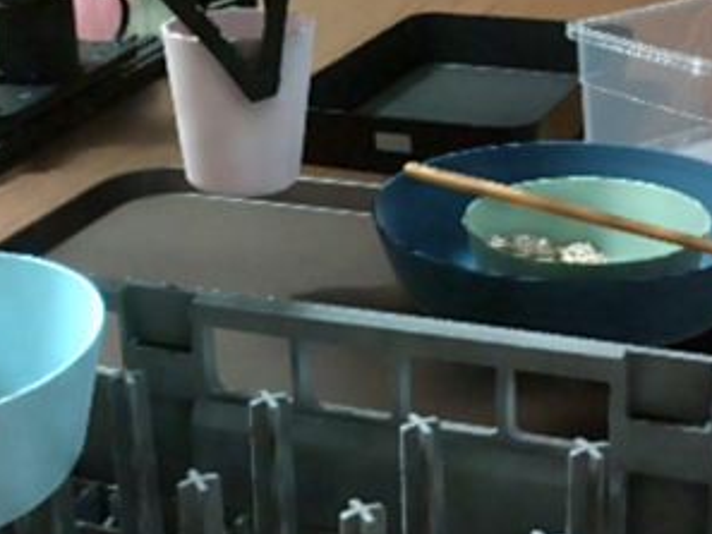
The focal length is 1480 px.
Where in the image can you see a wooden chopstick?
(492, 187)

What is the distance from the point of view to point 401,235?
79.0 centimetres

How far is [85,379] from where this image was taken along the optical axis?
0.42 metres

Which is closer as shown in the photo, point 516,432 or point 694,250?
point 516,432

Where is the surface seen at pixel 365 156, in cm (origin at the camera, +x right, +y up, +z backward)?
(0.6, 7.2, -96.4)

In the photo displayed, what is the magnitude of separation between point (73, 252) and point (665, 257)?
34.8 cm

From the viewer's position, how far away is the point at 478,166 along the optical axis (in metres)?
0.84

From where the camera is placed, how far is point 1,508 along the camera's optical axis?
40.9 cm

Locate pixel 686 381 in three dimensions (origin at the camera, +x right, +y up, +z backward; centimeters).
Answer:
(10.8, -3.7, -49.3)

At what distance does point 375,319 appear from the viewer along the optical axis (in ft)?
1.72

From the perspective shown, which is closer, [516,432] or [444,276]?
[516,432]

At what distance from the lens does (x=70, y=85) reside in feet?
3.46

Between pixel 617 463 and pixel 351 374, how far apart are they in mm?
211

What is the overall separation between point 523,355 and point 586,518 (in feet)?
0.22

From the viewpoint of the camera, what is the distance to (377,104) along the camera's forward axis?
1.11 m

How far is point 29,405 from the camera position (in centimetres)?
39.7

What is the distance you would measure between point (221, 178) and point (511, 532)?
0.27 m
